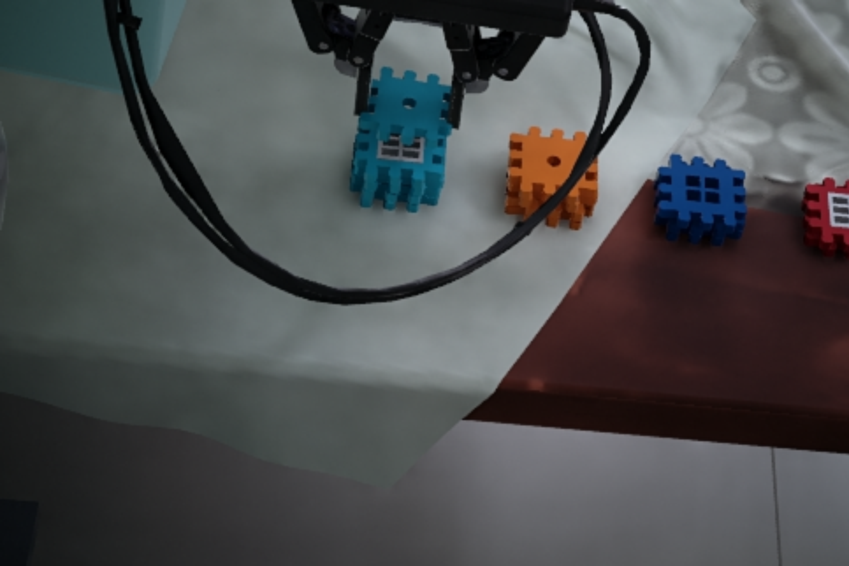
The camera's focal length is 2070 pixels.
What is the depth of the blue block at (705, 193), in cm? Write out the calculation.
Real span ~ 4.9 cm
Edges: (657, 188), (745, 198)
Span in pixels = sqrt((745 - 657)**2 + (198 - 188)**2) = 89 px
Distance from the camera = focal length * real span / span in pixels = 2070 * 4.9 / 89 = 114.0 cm
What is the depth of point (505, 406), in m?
1.064
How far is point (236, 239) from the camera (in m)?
0.831
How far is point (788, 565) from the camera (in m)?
2.004
